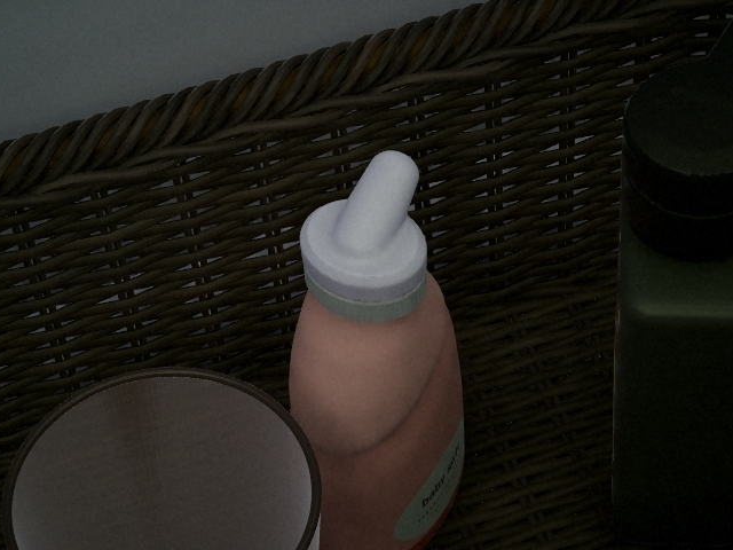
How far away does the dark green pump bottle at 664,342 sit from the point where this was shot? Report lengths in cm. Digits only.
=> 61.3
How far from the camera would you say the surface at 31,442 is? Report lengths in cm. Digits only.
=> 59.6
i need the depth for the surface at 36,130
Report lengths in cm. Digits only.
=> 70.4
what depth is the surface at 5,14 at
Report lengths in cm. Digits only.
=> 66.9
